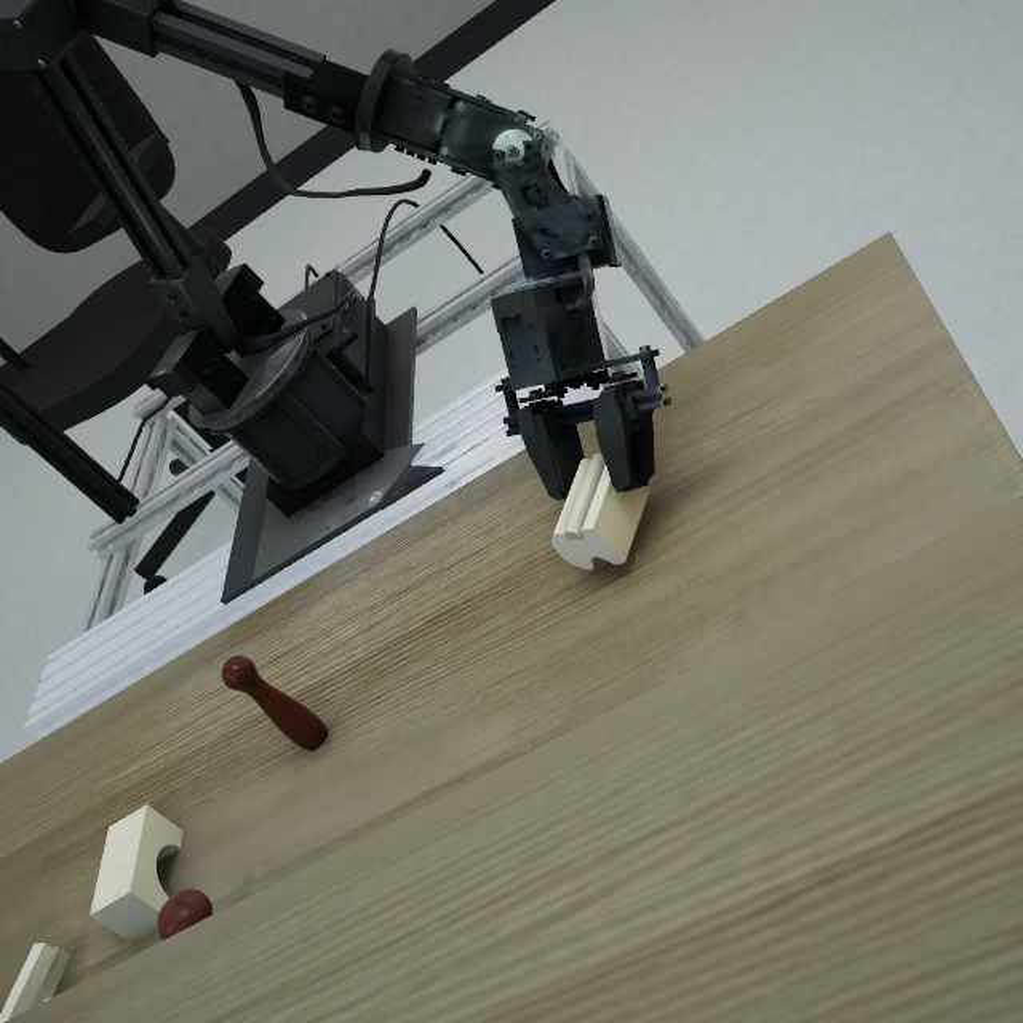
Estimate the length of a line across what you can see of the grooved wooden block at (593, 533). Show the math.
Real size ≈ 4.6 cm
Edge pixels: (582, 567), (612, 482)
Size in the image = sqrt((612 - 582)^2 + (567 - 482)^2) = 90 px
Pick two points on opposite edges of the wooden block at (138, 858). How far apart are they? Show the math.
Real size ≈ 6.9 cm
Edge pixels: (121, 936), (151, 807)
Size in the image = sqrt((151 - 121)^2 + (936 - 807)^2) = 132 px
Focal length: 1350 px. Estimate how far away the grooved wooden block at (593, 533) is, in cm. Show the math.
Depth = focal length * real size / size in the image = 1350 * 4.6 / 90 = 69.0 cm
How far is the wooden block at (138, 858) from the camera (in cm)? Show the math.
Depth = focal length * real size / size in the image = 1350 * 6.9 / 132 = 70.6 cm
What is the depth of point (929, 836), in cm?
31.1
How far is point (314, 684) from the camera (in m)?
0.78
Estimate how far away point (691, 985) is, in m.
0.32
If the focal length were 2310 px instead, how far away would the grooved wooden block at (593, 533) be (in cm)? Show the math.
Depth = focal length * real size / size in the image = 2310 * 4.6 / 90 = 118.1 cm
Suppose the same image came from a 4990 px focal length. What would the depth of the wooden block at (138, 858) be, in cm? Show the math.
Depth = focal length * real size / size in the image = 4990 * 6.9 / 132 = 260.8 cm
